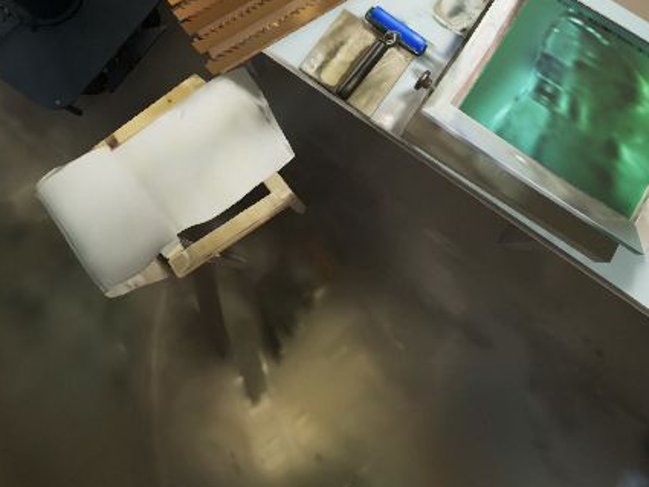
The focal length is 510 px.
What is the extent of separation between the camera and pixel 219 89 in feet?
3.515

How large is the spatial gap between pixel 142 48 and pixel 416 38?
3.331ft

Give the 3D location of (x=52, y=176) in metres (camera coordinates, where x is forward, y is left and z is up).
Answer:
(1.005, 0.501, 0.149)

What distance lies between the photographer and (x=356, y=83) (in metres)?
0.862

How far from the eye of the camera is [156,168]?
1.067 m

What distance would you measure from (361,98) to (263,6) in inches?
9.51

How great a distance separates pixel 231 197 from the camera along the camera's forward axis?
1.068m

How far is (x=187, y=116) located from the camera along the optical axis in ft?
3.515

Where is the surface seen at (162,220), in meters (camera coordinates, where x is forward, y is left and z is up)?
(1.047, 0.308, 0.069)

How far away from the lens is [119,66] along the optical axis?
1539mm

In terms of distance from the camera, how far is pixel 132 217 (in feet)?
3.361

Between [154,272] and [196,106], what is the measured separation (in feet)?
1.368

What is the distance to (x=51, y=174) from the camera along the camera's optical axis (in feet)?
3.298

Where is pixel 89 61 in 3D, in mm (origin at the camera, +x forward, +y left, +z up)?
(1422, 656, 534)

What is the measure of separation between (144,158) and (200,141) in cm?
11.5

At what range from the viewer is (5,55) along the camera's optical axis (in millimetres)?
1433

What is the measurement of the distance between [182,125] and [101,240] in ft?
0.866
